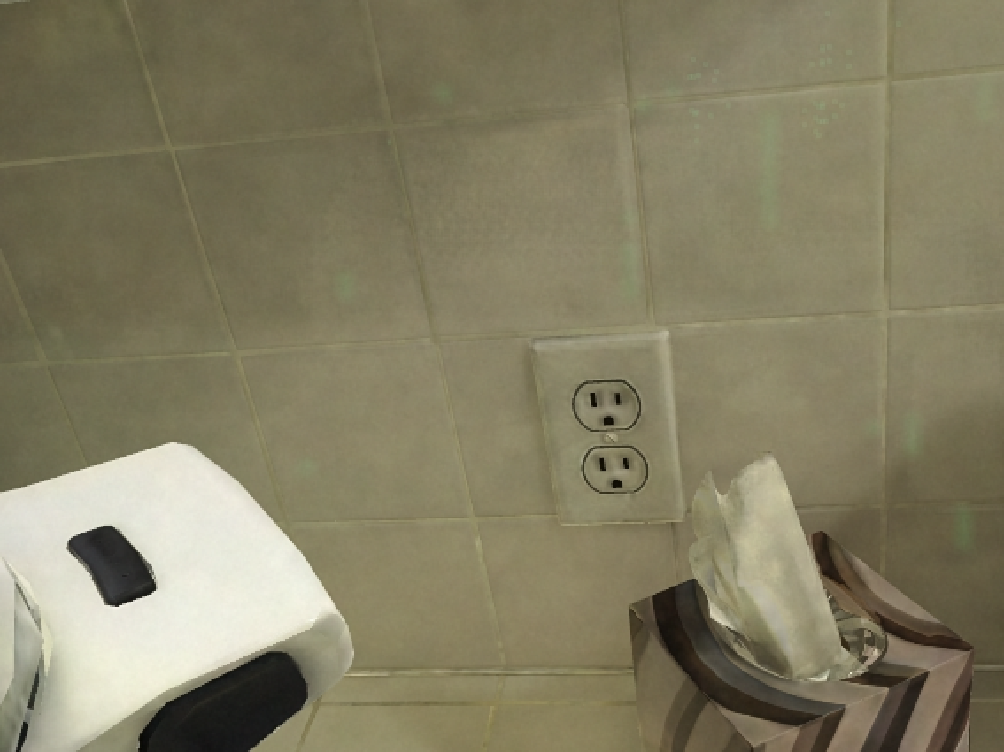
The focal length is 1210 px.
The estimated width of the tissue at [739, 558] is 4.7 cm.
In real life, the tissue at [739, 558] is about 8.3 cm long.
